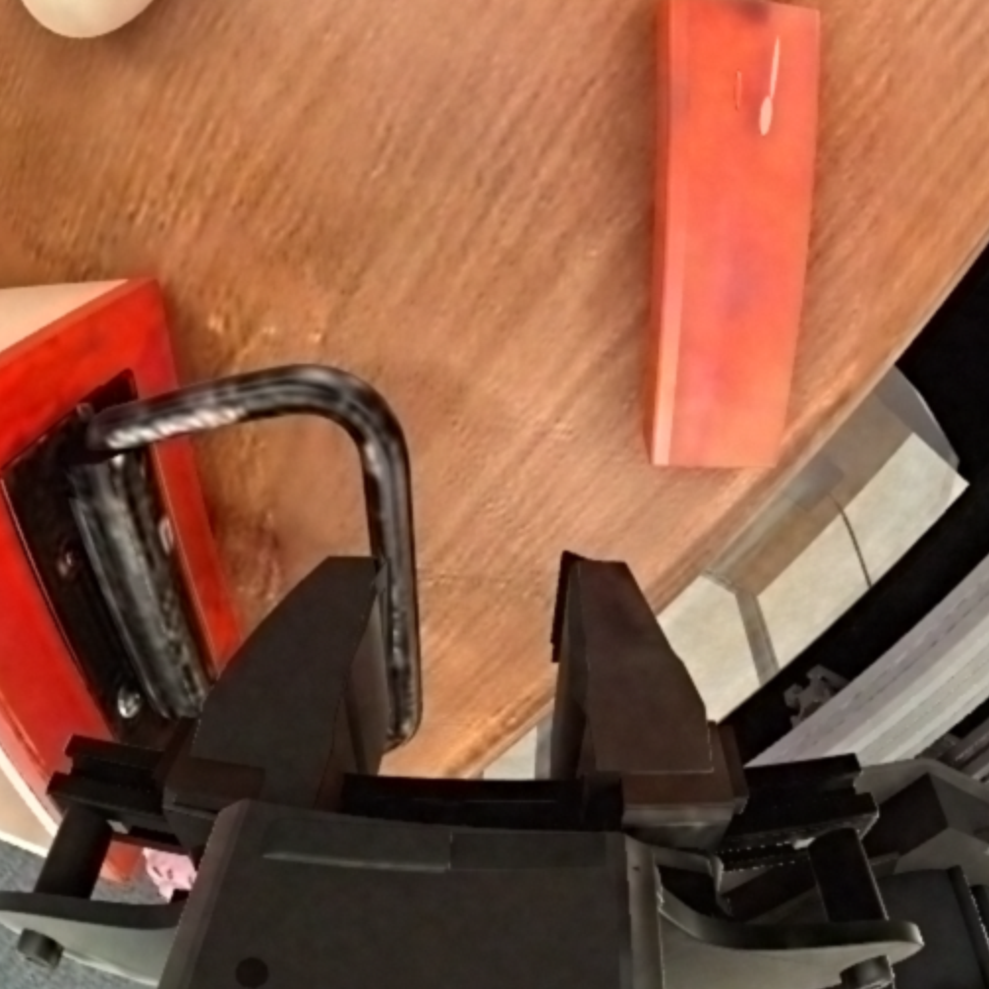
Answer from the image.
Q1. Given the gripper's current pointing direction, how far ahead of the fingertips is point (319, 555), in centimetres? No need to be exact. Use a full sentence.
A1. The gripper's remaining advance to be level with point (319, 555) is 6cm.

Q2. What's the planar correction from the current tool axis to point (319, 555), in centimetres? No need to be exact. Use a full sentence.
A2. The sideways and vertical offset from the gripper's axis to point (319, 555) is 4cm to the left and 4cm down.

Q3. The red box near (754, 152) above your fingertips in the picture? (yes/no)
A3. Yes.

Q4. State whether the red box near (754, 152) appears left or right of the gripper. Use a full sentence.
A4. Horizontally, the red box near (754, 152) is offset from the gripper to the right.

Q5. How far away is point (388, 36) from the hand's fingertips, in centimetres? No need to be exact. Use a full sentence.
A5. Measured at the fingertips, my distance to point (388, 36) is 10cm.

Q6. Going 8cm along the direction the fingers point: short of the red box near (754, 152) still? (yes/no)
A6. no

